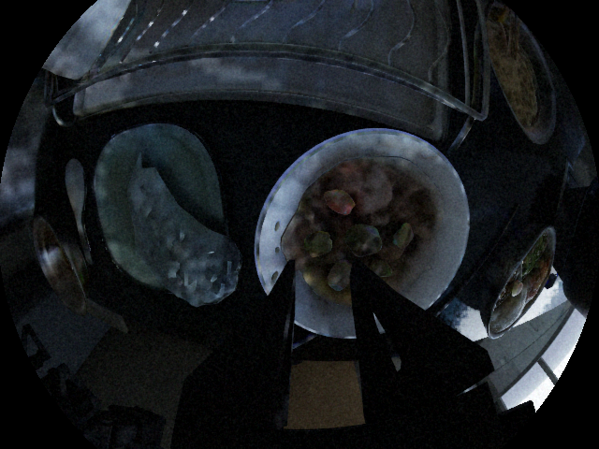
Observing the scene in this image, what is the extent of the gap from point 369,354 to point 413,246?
0.12 metres

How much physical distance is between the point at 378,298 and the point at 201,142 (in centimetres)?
15.9

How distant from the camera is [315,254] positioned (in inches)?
5.96

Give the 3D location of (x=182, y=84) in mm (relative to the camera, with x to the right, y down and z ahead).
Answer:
(-103, -123, 133)

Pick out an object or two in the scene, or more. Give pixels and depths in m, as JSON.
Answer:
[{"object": "metal dish rack", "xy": [456, 104], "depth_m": 0.086}, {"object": "spoon", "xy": [76, 190], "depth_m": 0.158}]

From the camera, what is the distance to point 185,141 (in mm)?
151

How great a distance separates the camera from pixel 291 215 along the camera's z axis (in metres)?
0.15

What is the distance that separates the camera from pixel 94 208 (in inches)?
6.32

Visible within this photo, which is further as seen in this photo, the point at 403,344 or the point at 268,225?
the point at 268,225

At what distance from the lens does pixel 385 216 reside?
0.15 metres

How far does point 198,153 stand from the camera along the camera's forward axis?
15.5 cm

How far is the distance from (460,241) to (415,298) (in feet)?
0.20

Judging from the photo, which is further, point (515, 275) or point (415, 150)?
point (515, 275)

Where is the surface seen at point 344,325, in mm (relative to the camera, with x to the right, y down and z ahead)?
(37, 82, 152)

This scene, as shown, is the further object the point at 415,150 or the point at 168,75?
the point at 168,75

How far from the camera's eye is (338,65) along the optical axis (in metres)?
0.09

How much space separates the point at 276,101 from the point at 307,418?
142.4 centimetres

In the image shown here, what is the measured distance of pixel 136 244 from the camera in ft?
0.53
